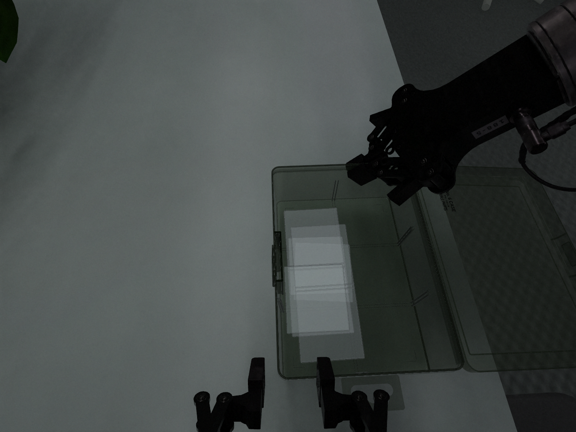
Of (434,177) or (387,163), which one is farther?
(387,163)

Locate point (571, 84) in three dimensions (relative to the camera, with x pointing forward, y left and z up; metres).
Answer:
(0.186, -0.156, 0.072)

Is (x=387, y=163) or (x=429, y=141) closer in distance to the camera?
(x=429, y=141)

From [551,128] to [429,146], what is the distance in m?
0.066

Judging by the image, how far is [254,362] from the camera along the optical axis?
18.4 centimetres

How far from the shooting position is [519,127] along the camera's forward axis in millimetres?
203

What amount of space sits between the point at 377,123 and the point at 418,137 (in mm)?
57

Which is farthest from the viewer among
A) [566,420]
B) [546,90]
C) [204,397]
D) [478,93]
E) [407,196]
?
[566,420]

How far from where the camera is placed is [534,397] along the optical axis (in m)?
0.683

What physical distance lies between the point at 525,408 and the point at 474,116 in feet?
2.385

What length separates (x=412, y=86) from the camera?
26.1 cm

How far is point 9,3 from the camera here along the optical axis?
12.13 inches

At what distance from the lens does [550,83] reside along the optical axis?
0.191 m

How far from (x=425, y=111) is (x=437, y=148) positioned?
35mm

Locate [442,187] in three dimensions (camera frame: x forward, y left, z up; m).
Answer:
(0.237, -0.108, 0.020)

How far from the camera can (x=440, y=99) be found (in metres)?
0.238

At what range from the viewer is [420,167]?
232 mm
